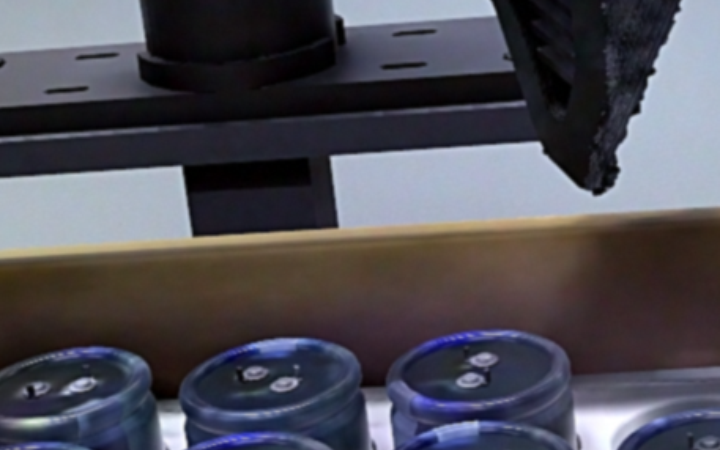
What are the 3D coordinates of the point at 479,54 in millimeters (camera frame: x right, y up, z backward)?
(38, 55, -630)

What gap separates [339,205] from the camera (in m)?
1.533

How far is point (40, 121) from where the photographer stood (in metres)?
0.632

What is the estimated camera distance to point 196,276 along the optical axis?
443mm

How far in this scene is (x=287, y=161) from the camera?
25.28 inches

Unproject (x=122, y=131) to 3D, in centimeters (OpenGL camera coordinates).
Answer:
(-7.5, 3.0, -62.8)

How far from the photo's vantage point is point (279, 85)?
2.037 ft

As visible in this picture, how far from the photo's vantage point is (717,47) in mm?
1707

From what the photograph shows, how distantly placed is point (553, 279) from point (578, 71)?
106 mm

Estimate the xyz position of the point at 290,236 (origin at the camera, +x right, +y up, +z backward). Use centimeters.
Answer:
(-1.5, -0.3, -44.3)

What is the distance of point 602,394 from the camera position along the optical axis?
432 mm

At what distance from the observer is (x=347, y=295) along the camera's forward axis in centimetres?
44.1

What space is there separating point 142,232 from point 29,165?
3.006ft

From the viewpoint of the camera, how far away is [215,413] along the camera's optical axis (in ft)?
1.309

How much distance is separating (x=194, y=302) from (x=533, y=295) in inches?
3.00
